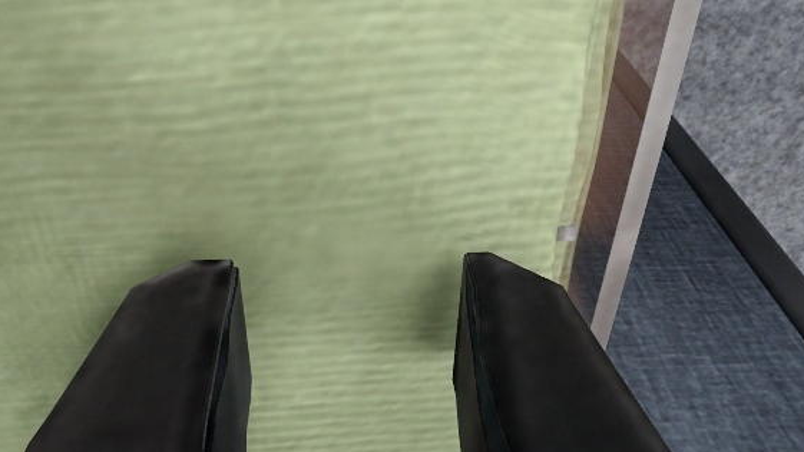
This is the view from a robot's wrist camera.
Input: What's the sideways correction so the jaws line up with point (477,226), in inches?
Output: Right: 0.6 inches
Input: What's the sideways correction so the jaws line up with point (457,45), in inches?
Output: Right: 0.5 inches
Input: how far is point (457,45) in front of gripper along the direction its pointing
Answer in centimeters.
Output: 0.7 centimeters
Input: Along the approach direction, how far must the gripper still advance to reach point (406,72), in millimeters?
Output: 6 millimeters
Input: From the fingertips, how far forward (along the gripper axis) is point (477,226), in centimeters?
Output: 0.5 centimeters
